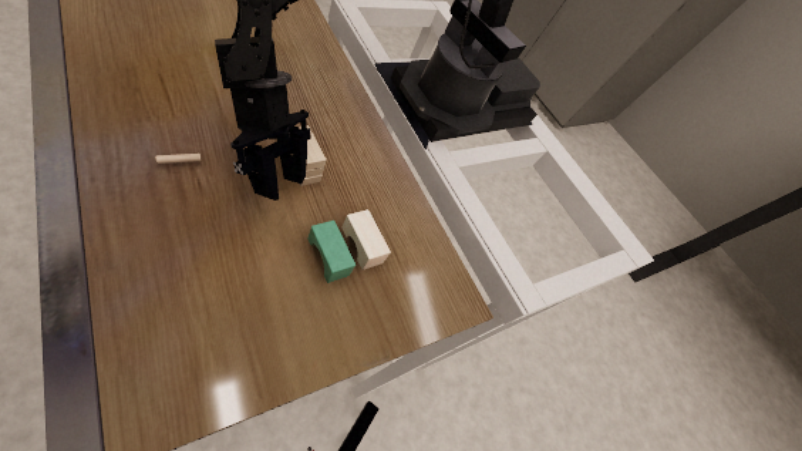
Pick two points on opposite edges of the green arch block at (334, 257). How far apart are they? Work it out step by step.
True span ≈ 6.4 cm
Edges: (319, 223), (343, 277)
Apparent span = √((343 - 319)² + (277 - 223)²) = 59 px
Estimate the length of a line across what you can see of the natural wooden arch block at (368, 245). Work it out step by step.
True span ≈ 6.5 cm
Edges: (352, 213), (378, 264)
Apparent span = √((378 - 352)² + (264 - 213)²) = 57 px
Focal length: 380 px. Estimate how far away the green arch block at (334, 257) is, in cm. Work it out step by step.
Depth = focal length · true span / apparent span = 380 · 6.4 / 59 = 41.2 cm
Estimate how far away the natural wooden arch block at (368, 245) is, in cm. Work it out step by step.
Depth = focal length · true span / apparent span = 380 · 6.5 / 57 = 43.3 cm
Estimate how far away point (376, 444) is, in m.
1.024
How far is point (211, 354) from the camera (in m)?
0.344
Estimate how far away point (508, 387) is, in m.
1.205
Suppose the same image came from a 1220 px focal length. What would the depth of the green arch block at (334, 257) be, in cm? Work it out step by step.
Depth = focal length · true span / apparent span = 1220 · 6.4 / 59 = 132.3 cm
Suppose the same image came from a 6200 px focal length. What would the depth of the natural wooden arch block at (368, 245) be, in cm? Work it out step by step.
Depth = focal length · true span / apparent span = 6200 · 6.5 / 57 = 707.0 cm
